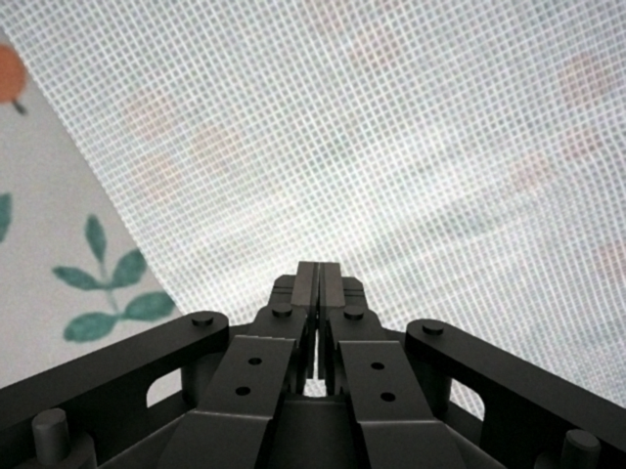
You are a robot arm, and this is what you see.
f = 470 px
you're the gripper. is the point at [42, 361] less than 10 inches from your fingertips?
Yes.

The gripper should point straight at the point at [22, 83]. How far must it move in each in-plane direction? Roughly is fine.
Left by 5 inches, up by 3 inches.

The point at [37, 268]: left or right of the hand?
Left.

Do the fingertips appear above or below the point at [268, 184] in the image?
Below.

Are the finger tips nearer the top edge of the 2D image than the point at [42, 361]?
Yes.

